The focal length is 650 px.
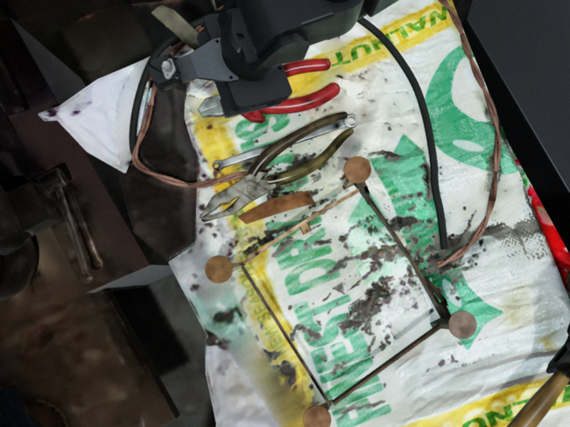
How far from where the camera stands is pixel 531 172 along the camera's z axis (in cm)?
102.5

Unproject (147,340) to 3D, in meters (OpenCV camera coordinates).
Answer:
(-0.247, 0.229, 1.174)

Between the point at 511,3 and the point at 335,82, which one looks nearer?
the point at 335,82

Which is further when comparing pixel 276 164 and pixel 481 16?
pixel 481 16

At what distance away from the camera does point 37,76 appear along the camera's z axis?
2.986 ft

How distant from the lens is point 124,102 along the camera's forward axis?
84.4 cm

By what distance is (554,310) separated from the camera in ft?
2.654

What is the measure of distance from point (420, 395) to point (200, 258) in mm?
323

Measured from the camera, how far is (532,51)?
95.7 cm

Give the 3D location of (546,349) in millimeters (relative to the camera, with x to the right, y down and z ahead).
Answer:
(323, 169, 807)

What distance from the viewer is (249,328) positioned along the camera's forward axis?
0.820 metres

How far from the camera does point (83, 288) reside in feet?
2.887

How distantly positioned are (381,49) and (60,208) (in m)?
0.471

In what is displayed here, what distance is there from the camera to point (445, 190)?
0.828m

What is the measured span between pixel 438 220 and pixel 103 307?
478 millimetres

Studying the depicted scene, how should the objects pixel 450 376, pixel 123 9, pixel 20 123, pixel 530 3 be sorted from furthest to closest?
pixel 123 9 → pixel 530 3 → pixel 20 123 → pixel 450 376

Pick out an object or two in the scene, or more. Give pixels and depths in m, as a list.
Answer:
- red handled pliers (325, 92): 0.824 m
- flat reddish-brown strip (304, 200): 0.827 m
- black cable (432, 174): 0.821 m
- grey flat file (180, 29): 0.836 m
- dark bench vice (16, 216): 0.821 m

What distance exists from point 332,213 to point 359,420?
258 millimetres
